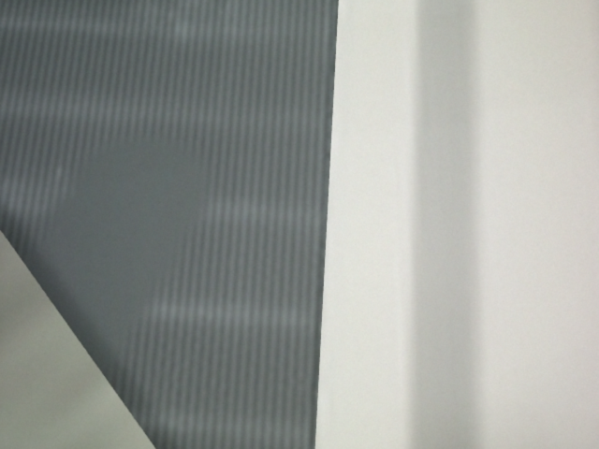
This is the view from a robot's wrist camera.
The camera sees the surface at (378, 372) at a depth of 134 mm.
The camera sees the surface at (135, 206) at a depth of 149 mm.
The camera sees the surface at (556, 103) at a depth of 146 mm.
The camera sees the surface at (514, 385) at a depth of 131 mm.
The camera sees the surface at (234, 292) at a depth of 142 mm.
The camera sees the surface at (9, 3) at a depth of 165 mm.
